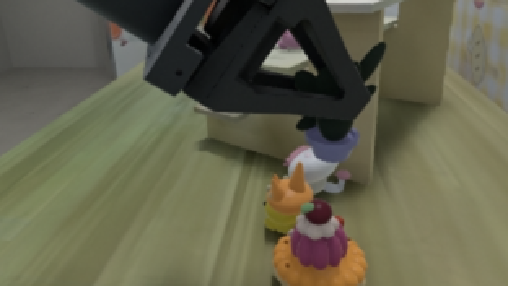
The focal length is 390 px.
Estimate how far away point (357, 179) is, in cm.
36.5
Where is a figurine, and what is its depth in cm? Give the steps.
Pixel: (321, 265)
Endpoints: (281, 284), (347, 237)
Apparent size = √((347 − 281)² + (284 − 237)²) = 81 px
True size ≈ 4.9 cm
Depth = focal length × true size ÷ apparent size = 390 × 4.9 ÷ 81 = 23.6 cm
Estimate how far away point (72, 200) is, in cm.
37.9
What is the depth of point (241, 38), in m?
0.152
